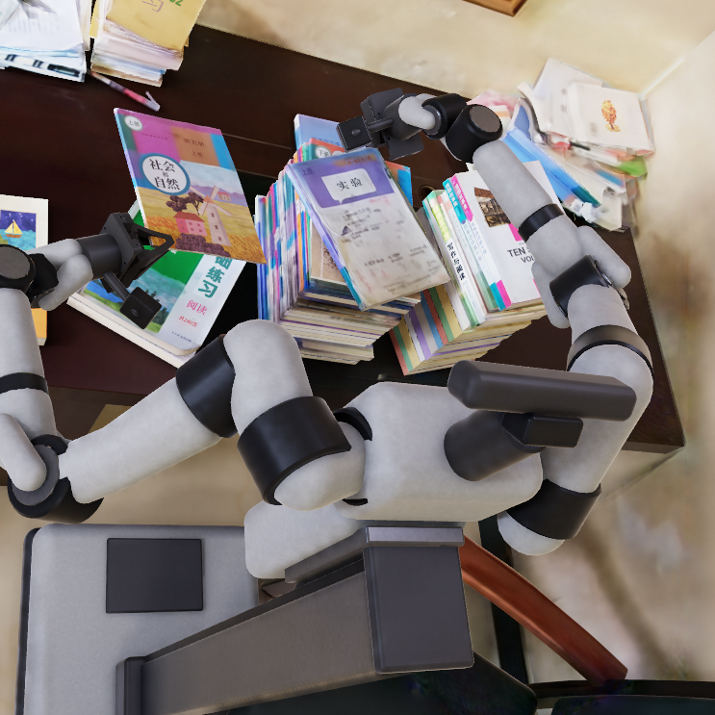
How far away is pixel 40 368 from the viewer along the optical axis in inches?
39.64

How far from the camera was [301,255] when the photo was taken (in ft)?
4.375

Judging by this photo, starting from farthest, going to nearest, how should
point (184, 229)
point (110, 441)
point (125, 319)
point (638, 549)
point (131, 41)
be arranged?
1. point (638, 549)
2. point (131, 41)
3. point (125, 319)
4. point (184, 229)
5. point (110, 441)

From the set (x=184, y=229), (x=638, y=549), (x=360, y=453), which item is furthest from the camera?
(x=638, y=549)

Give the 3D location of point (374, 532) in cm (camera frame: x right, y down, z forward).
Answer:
(1.8, 17.9, 90.2)

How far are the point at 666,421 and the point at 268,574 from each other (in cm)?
108.8

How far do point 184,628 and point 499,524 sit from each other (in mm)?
1038

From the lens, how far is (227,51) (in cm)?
172.2

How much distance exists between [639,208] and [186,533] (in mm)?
1261

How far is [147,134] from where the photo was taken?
1.322m

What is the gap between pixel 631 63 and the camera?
1.977 m

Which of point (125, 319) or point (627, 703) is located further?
point (627, 703)

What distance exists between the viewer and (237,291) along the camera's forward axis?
59.60 inches

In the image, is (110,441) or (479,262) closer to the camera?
(110,441)

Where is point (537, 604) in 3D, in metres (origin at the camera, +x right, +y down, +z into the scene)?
(0.335, 0.461, 1.654)

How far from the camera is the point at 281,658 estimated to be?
42.43 inches

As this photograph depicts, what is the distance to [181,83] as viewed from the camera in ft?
5.374

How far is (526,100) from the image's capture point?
1.954 m

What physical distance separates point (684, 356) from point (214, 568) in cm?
109.9

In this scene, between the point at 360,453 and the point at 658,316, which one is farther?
the point at 658,316

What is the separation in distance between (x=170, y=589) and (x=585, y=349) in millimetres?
1197

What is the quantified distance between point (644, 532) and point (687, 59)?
105.1 cm

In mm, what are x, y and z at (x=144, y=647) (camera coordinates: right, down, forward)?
(-423, 575, 1751)
